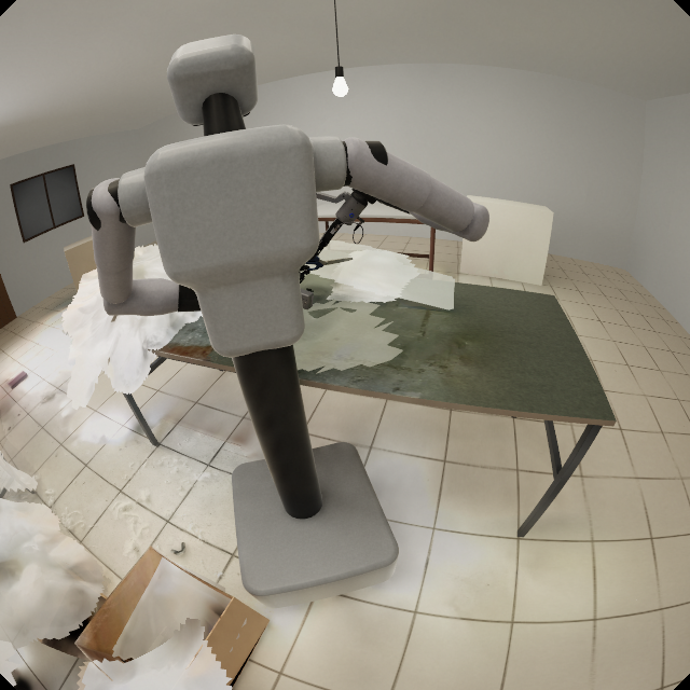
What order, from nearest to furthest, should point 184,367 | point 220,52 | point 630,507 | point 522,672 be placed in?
point 220,52 → point 522,672 → point 630,507 → point 184,367

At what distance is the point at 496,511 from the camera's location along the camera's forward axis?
1116 millimetres

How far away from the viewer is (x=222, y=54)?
336mm

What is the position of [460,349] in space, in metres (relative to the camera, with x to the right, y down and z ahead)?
(0.332, 0.014, 0.901)

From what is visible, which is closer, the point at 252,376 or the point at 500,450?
the point at 252,376

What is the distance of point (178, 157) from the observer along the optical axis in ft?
1.170

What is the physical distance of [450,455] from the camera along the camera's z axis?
1.391 m

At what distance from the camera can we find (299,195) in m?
0.434

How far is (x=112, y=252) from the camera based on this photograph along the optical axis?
18.98 inches

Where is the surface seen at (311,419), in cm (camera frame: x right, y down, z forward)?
(-17.3, 38.2, 164.1)

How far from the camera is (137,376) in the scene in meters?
1.013

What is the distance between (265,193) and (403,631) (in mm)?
1230

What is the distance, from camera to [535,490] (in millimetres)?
1165

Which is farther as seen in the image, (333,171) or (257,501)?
(257,501)

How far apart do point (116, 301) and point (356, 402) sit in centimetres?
132.5

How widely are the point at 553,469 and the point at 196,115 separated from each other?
1.291m

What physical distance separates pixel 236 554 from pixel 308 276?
3.645ft
